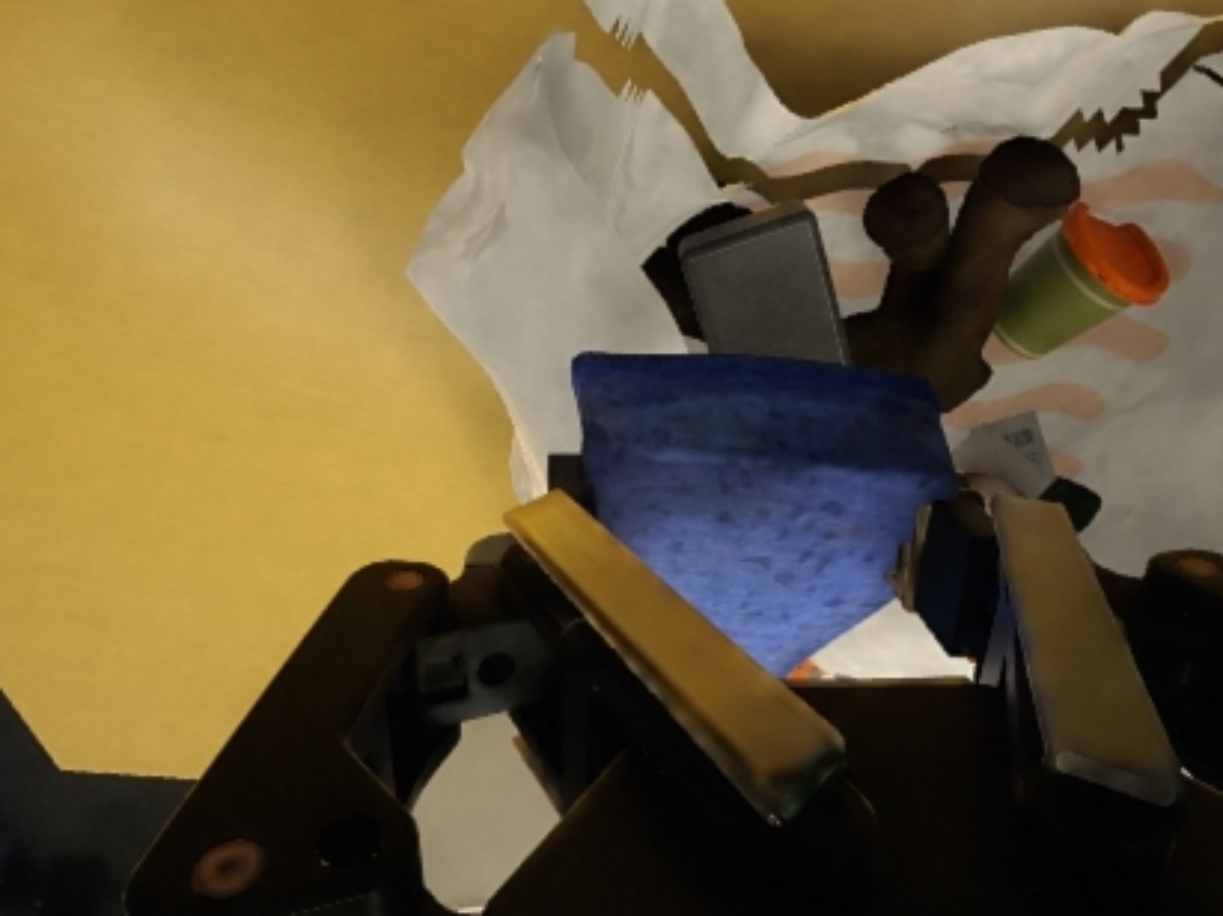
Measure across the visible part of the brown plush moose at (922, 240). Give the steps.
Physical span ≈ 6.4 cm
Edge pixels: (863, 211), (1008, 282)
Span in pixels = sqrt((1008 - 863)^2 + (282 - 211)^2) = 161 px
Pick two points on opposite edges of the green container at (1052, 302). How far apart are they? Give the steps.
Physical span ≈ 4.5 cm
Edge pixels: (1005, 345), (1088, 271)
Span in pixels = sqrt((1088 - 1005)^2 + (345 - 271)^2) = 111 px
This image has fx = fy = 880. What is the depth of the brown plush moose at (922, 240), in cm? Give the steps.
Distance from the camera = focal length * physical span / span in pixels = 880 * 6.4 / 161 = 35.0 cm
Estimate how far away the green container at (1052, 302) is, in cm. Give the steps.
Distance from the camera = focal length * physical span / span in pixels = 880 * 4.5 / 111 = 35.7 cm
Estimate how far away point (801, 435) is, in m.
0.143
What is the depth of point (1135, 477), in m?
0.485
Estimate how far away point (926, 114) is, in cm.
29.8
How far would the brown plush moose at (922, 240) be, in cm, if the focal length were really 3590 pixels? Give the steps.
Distance from the camera = focal length * physical span / span in pixels = 3590 * 6.4 / 161 = 142.7 cm
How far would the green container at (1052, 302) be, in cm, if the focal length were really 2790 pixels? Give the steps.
Distance from the camera = focal length * physical span / span in pixels = 2790 * 4.5 / 111 = 113.1 cm
